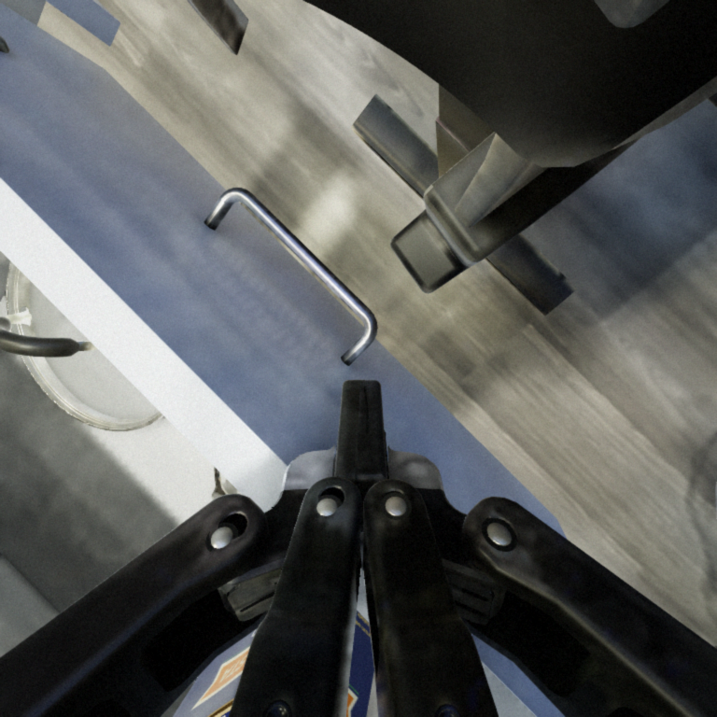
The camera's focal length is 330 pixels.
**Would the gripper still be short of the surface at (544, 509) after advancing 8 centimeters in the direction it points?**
no

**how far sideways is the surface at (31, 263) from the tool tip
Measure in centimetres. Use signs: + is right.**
-9.3

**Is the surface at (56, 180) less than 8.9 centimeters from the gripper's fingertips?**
no

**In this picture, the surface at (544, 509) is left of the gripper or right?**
right

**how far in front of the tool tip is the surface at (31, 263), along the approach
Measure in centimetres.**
1.0

